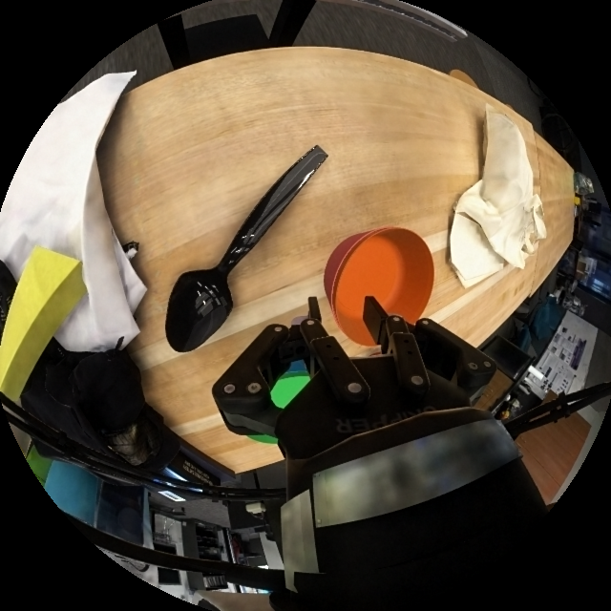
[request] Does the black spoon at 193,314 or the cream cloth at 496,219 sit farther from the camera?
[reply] the cream cloth
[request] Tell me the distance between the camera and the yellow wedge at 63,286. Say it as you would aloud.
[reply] ten centimetres
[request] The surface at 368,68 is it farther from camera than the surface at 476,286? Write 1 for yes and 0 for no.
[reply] 0
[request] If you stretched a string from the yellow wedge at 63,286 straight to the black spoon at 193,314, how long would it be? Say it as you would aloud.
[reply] thirteen centimetres
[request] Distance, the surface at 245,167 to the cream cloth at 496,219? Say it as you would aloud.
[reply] thirty-five centimetres
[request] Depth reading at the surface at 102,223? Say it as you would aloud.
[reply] twelve centimetres
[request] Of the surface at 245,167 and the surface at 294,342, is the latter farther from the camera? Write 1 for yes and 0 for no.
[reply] 0
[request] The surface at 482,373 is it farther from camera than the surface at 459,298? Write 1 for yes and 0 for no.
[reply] 0
